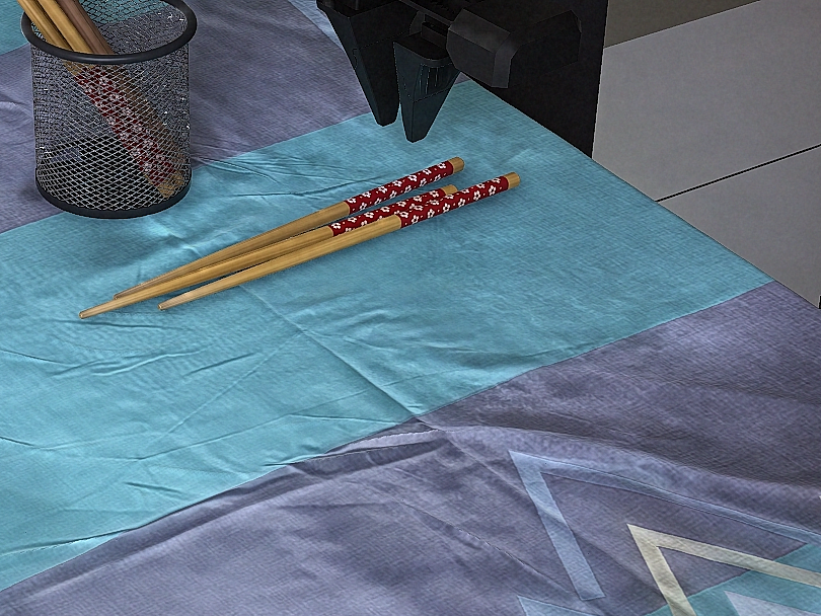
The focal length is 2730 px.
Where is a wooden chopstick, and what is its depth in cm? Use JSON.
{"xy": [407, 182], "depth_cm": 148.1}
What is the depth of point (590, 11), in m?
1.765
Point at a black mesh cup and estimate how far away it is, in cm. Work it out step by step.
Position in the image: (105, 193)
Endpoints: (108, 4), (108, 218)
Size in pixels = 218 - 4 = 214 px
Actual size ~ 12.1 cm
Distance = focal length * actual size / size in pixels = 2730 * 12.1 / 214 = 154.4 cm
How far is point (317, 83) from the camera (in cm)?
159.7
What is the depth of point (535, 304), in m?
1.390
